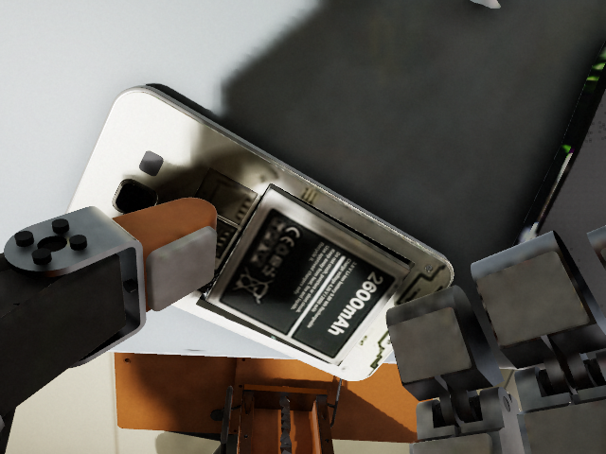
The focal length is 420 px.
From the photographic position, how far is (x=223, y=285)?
163mm

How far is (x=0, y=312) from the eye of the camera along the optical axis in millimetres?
88

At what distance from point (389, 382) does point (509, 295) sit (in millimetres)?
689

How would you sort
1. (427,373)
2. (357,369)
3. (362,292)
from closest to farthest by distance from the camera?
(427,373)
(362,292)
(357,369)

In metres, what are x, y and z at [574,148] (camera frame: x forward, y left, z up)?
(0.150, -0.098, 0.028)

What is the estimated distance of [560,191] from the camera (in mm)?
156

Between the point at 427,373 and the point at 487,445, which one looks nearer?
the point at 487,445

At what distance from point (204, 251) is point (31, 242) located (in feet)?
0.150

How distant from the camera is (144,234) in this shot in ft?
0.391

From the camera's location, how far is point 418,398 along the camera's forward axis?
155 millimetres

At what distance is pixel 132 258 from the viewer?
0.374ft

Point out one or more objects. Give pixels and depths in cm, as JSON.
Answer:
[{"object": "phone battery", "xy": [293, 260], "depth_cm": 15.9}]

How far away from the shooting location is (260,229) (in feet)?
0.506

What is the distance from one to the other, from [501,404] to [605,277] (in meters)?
0.081

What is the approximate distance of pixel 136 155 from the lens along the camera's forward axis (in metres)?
0.140

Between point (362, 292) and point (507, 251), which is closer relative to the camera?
point (507, 251)

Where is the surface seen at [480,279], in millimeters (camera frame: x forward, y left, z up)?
(142, -61, -18)

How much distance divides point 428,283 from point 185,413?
72.7cm
